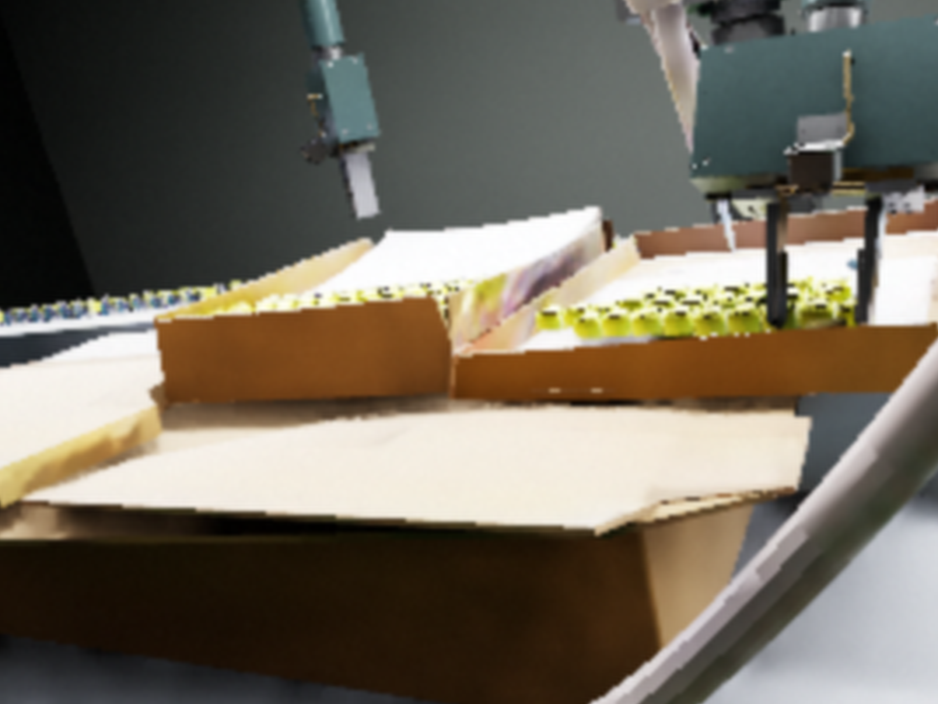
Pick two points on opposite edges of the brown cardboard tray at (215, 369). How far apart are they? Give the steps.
True size ≈ 28.6 cm
Opposite edges: (154, 334), (524, 306)
Size in the image = sqrt((524 - 154)^2 + (334 - 306)^2) = 371 px
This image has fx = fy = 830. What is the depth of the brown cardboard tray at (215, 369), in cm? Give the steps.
Depth = focal length * true size / size in the image = 830 * 28.6 / 371 = 64.0 cm
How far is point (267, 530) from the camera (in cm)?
41.9
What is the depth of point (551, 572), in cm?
39.3
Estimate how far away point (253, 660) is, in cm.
50.7
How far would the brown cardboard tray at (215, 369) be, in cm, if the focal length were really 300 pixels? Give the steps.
Depth = focal length * true size / size in the image = 300 * 28.6 / 371 = 23.1 cm
